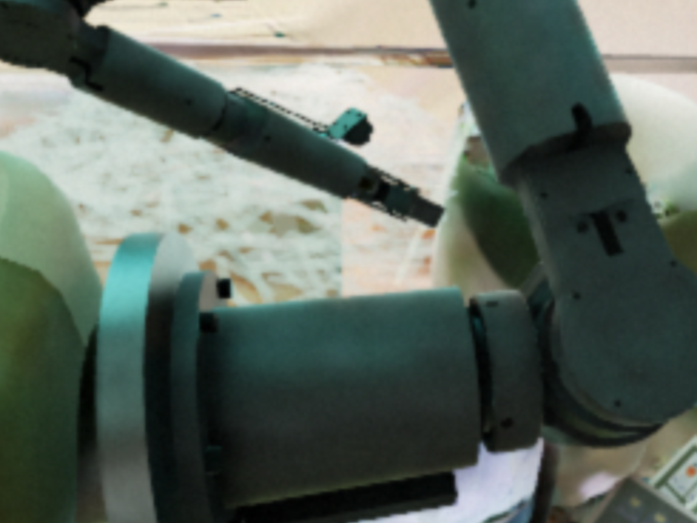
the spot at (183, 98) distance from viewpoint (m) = 0.60
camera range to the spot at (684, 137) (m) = 1.11
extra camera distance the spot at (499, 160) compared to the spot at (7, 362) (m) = 0.06
